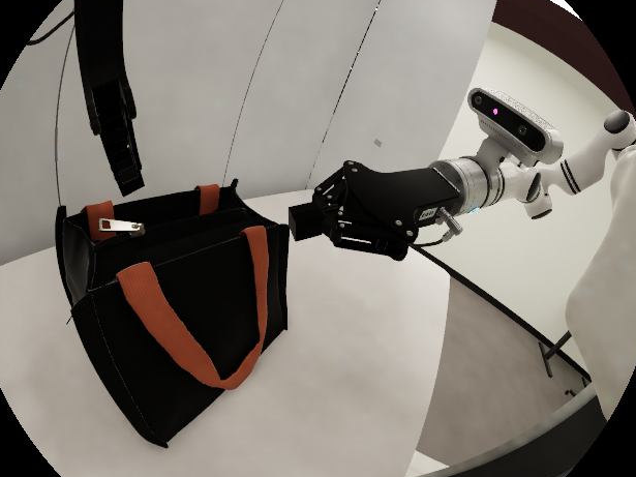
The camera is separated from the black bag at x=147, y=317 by 120 mm.
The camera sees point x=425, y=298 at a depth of 532 mm.
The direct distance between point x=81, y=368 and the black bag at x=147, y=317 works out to 179 mm.
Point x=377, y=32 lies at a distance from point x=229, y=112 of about 623 mm.
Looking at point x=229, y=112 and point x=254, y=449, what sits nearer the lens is point x=254, y=449.
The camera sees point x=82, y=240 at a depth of 114 mm.
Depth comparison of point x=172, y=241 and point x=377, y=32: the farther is point x=377, y=32.
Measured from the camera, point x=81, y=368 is 140 mm away.
